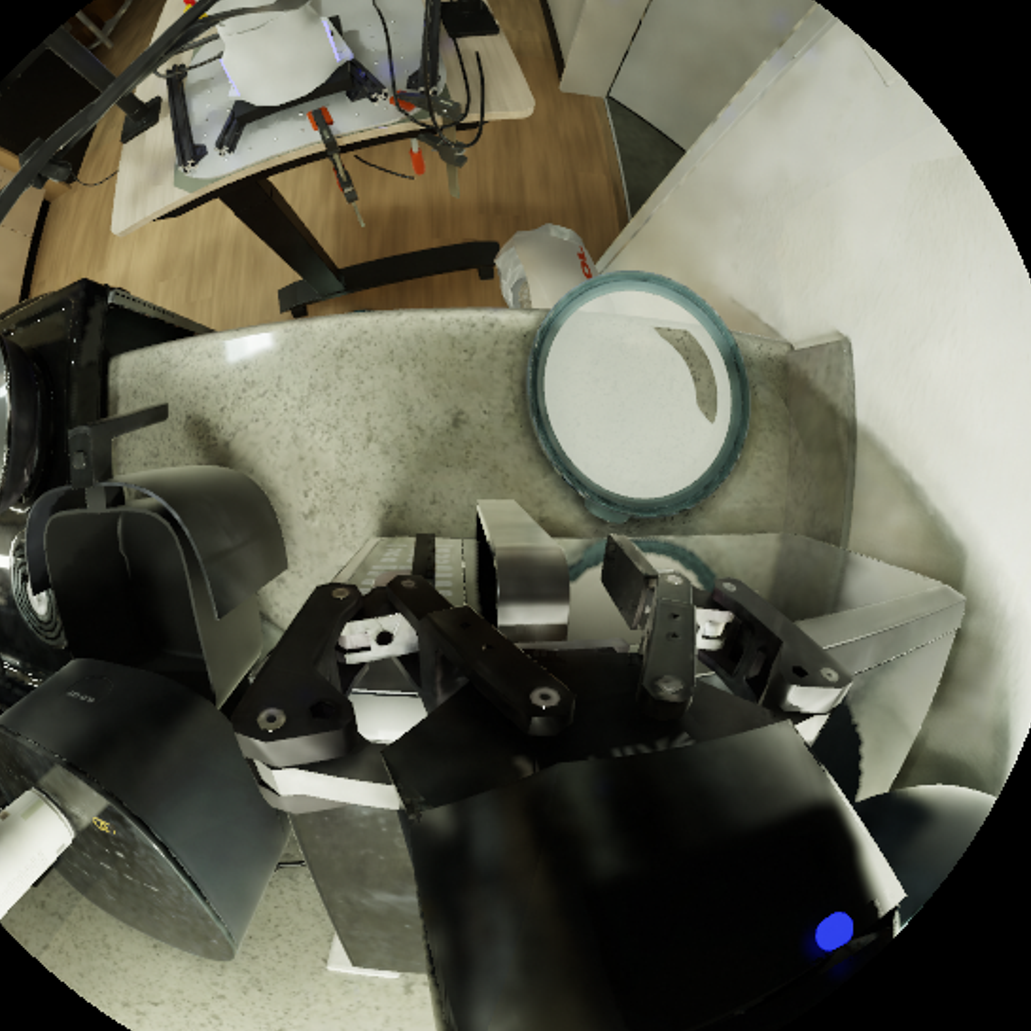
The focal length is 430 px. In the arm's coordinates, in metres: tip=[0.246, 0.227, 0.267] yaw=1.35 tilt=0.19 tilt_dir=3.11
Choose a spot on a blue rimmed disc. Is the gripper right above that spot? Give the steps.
Blue rimmed disc: at (621, 384)
Spot straight below the gripper: (483, 485)
Gap right in the picture ≈ 0.140 m
Gap up in the picture ≈ 0.107 m
Picture right, in the arm's axes = (cos(yaw), sin(yaw)) = (cos(1.35), sin(1.35)) = (0.219, 0.976)
Picture up, in the arm's axes = (-sin(yaw), cos(yaw)) = (-0.976, 0.219)
Move = gap right × picture right + gap up × picture up = 0.140 × (0.219, 0.976) + 0.107 × (-0.976, 0.219) = (-0.074, 0.160) m
Target = tip + move = (0.246, 0.227) + (-0.074, 0.160) = (0.172, 0.387) m
Distance to move = √((-0.074)² + 0.160²) = 0.176 m
Lined up (within 0.02 m)? 0.176 ≥ 0.02, so no
